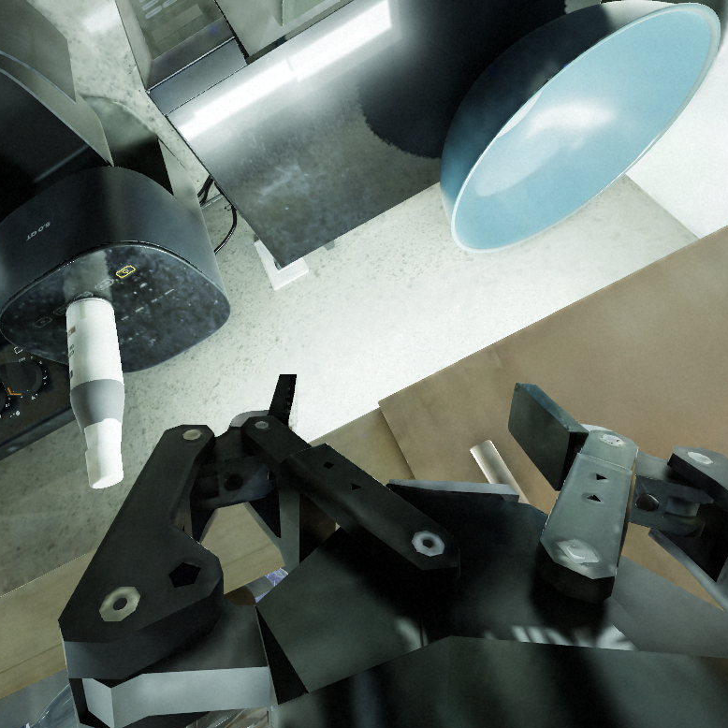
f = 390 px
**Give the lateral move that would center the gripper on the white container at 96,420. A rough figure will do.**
27 cm to the left.

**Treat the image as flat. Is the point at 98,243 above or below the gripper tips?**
Above.

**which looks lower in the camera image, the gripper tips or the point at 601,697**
The point at 601,697.

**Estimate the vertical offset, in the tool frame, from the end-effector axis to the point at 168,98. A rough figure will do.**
17 cm up.

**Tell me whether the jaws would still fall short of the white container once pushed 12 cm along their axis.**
Yes.

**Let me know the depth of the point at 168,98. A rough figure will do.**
About 34 cm.

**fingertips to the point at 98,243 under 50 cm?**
Yes.

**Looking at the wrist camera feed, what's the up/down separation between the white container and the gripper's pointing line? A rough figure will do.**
14 cm down.

